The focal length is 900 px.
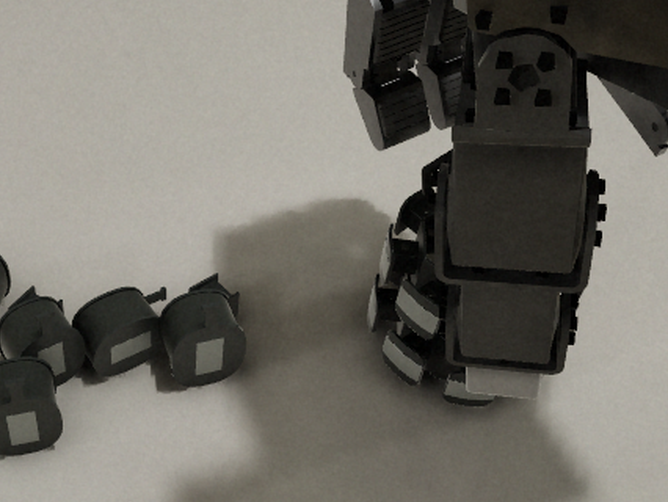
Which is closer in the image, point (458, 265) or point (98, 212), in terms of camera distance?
point (458, 265)

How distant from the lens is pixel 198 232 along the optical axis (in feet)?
1.44

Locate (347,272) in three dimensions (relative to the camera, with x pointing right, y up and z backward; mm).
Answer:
(6, -10, -433)

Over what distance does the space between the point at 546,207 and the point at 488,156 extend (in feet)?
0.06

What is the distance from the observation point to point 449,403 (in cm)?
38.4

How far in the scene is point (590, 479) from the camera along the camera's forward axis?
0.37m

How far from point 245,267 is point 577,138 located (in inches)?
10.09

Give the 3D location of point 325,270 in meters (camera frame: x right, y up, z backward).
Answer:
(-0.004, -0.009, -0.432)

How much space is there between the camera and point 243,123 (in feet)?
1.67

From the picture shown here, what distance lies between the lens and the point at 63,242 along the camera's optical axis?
1.385ft

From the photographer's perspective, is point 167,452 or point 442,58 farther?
point 442,58

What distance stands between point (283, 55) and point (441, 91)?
0.21 metres

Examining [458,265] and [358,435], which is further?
[358,435]

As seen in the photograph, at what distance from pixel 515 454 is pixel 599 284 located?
0.12 meters

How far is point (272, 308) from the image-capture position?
1.344ft

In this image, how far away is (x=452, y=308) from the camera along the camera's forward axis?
0.808ft

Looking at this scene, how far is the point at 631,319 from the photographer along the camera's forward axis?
0.44 meters
